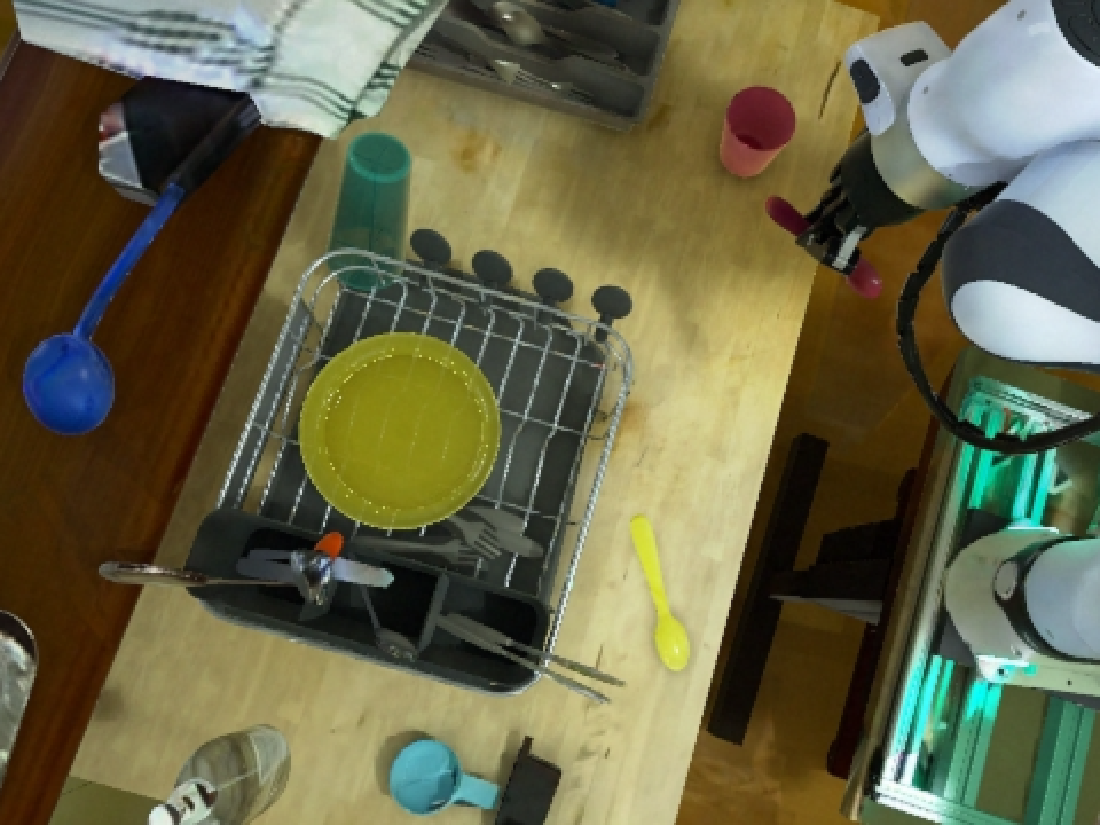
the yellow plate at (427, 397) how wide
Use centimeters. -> 18.4 cm
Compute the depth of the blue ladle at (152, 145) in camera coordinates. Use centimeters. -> 75.7 cm
